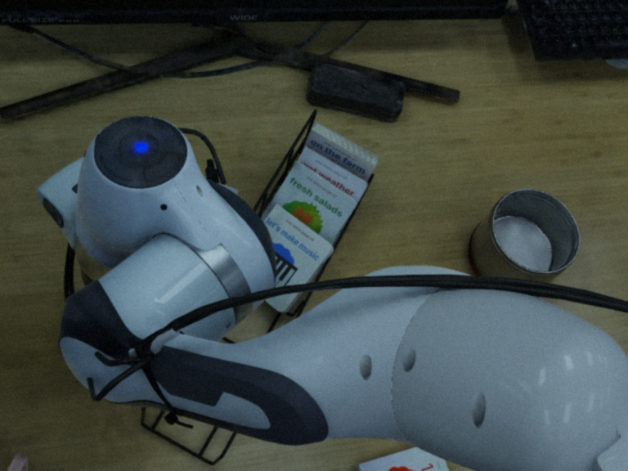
### Depth to the round metal container near (521,248), please. (in millimeters) Just the number.
1265

### which is nearer, the surface at (419,307) or the black wire rack near (297,140)
surface at (419,307)

### The surface at (190,177) further away than the surface at (392,185)? Yes or no?
No.

### The white booklet near (312,159): less than 640 millimetres from camera? Yes or no?
No.

### How long would a straight line from the black wire rack near (297,140) to the round metal container near (521,248) be? (in millimeters) Just the number.
326

### Report the depth value at the surface at (437,262). (in millimeters) Just the number.
1260

### distance camera the surface at (283,338)
(in millimeters) Just the number.
624

